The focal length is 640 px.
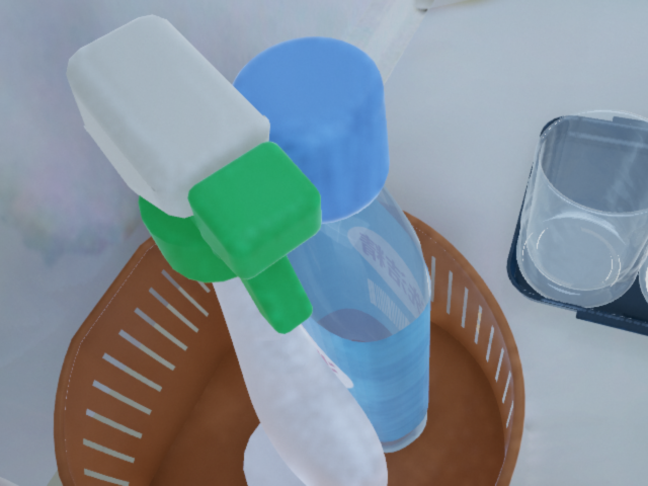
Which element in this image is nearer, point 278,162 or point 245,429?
point 278,162

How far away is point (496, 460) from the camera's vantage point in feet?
1.035

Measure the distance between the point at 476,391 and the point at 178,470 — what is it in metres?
0.162

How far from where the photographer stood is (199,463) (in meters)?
0.336

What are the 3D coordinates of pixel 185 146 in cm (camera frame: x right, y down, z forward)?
(-2.4, -1.7, 11.2)

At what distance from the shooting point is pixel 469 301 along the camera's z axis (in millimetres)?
296

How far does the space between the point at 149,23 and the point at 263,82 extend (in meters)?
0.044

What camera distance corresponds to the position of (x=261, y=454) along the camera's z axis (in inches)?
12.12

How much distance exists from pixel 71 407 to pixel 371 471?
132 mm

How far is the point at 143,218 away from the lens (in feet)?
0.486

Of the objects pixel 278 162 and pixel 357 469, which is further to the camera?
pixel 357 469

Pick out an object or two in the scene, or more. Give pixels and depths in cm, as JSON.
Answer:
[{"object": "clear glass", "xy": [566, 228], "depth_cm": 30.0}, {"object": "green white spray bottle", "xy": [241, 237], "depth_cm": 10.2}]

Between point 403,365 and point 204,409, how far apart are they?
0.520 feet

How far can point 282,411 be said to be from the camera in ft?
0.748

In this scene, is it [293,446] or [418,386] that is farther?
[418,386]

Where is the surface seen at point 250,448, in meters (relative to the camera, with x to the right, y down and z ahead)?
(-0.036, 0.100, 0.310)

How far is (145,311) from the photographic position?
314 millimetres

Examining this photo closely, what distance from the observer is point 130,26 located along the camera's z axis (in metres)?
0.129
